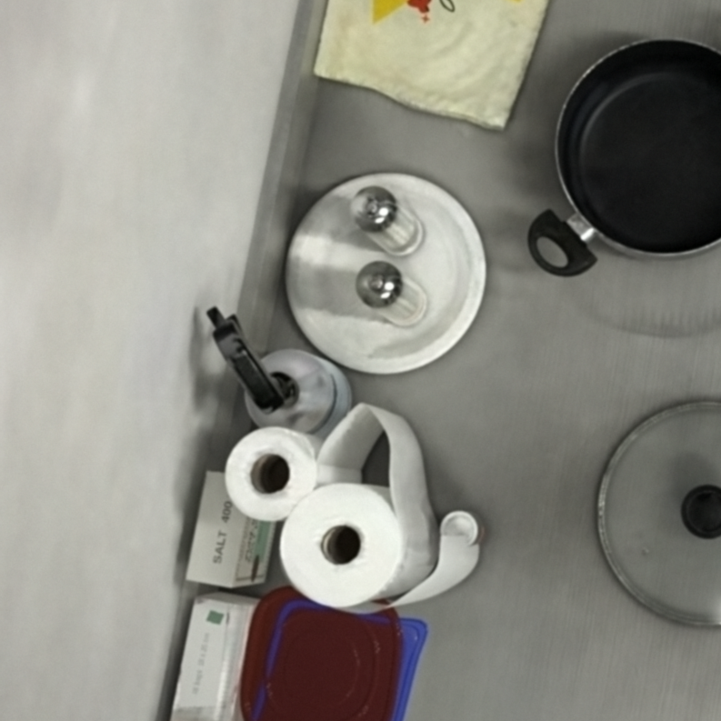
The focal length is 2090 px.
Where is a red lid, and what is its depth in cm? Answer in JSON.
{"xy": [319, 682], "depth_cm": 225.4}
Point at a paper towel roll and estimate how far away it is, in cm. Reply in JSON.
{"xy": [391, 525], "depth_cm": 208.4}
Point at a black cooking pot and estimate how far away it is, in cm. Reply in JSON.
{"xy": [679, 145], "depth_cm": 239.9}
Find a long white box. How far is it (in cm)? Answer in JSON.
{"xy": [215, 657], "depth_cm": 223.6}
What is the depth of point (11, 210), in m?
1.56
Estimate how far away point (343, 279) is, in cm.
240.0
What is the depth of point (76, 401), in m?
1.79
